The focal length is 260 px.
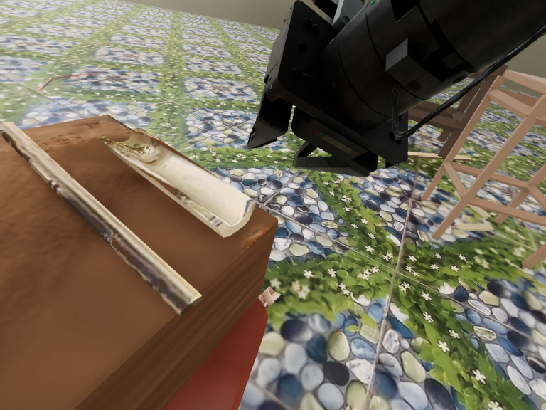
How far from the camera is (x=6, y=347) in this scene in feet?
0.335

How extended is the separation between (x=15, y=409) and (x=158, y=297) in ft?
0.183

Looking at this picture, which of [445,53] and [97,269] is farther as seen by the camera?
[97,269]

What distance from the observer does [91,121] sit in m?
0.254

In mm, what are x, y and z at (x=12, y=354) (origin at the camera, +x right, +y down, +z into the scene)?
(-101, 58, 101)

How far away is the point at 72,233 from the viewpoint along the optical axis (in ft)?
0.489

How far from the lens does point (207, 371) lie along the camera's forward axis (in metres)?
0.202

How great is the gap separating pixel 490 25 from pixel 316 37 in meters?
0.085

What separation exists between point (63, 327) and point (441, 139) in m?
1.775

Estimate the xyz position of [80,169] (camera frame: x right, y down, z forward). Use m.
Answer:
(-0.144, -0.027, 0.195)

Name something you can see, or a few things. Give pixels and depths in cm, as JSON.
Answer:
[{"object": "bare wooden stool", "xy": [520, 107], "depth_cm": 59.1}]

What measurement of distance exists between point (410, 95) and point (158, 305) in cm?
15.7

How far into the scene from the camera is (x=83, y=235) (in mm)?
149

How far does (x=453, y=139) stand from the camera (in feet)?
4.032

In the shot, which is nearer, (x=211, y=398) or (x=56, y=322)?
(x=56, y=322)

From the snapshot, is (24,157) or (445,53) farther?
(24,157)

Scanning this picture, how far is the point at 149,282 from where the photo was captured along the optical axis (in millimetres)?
130

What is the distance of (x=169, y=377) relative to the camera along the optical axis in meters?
0.154
